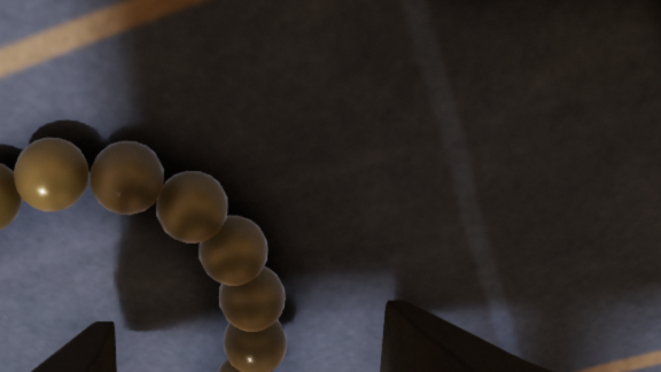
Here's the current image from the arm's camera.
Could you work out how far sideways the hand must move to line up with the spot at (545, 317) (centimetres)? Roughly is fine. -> From here, 5cm right.
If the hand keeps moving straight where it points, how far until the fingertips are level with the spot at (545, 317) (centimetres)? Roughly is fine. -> It's 1cm.
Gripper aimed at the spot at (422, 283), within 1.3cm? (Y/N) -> N
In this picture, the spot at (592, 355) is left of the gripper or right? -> That's right.
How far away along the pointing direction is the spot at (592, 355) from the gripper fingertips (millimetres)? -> Around 14mm to go.
